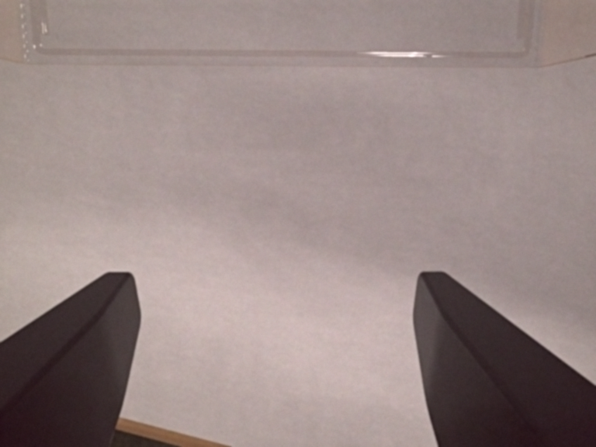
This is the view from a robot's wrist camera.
depth of pixel x=582, y=258 - 17.7 centimeters
pixel x=230, y=363 z distance from camera - 18.1 centimeters
farther object (pixel x=96, y=420 | pixel x=320, y=141) - Pixel x=320, y=141
pixel x=74, y=157 observed depth - 16.7 centimeters
pixel x=179, y=92 z-depth - 16.4 centimeters
